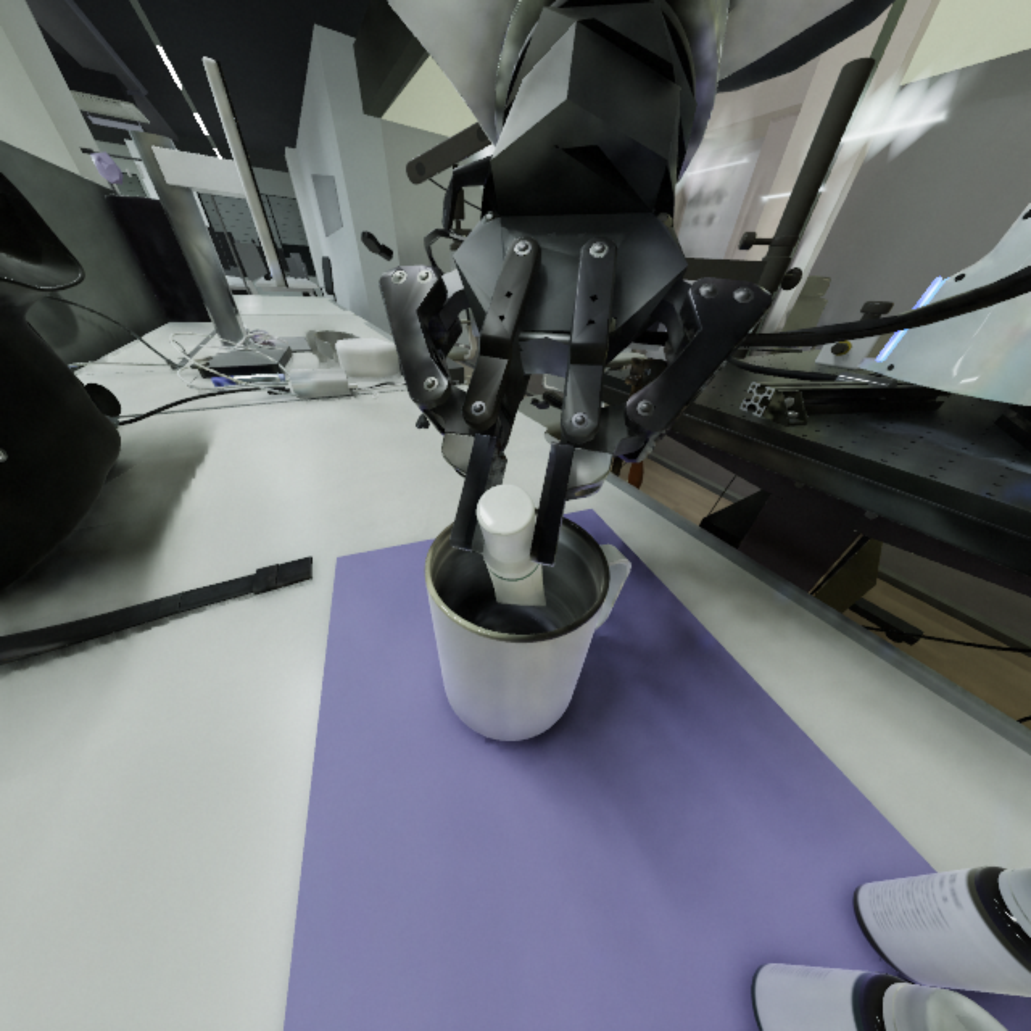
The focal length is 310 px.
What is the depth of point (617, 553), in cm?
17.7
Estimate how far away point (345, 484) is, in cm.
37.8
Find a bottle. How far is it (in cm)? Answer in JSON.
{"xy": [973, 919], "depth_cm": 9.6}
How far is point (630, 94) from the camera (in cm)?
9.6
